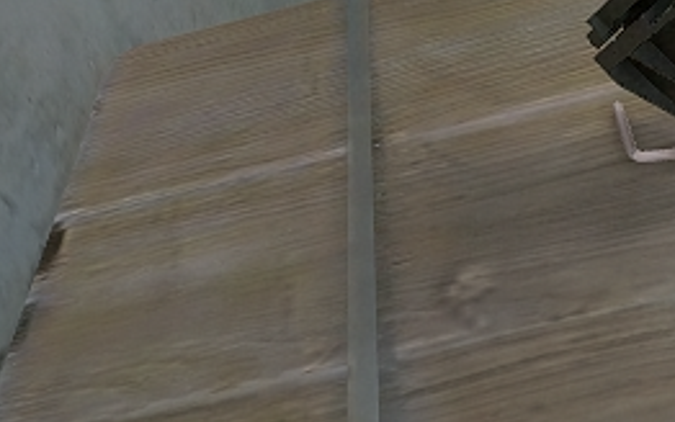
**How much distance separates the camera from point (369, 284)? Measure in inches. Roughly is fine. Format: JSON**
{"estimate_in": 19}

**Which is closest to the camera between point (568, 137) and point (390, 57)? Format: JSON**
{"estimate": "point (568, 137)"}

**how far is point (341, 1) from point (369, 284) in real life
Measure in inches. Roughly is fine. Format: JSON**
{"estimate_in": 13}

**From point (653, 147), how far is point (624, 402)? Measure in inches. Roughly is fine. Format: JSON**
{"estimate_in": 7}

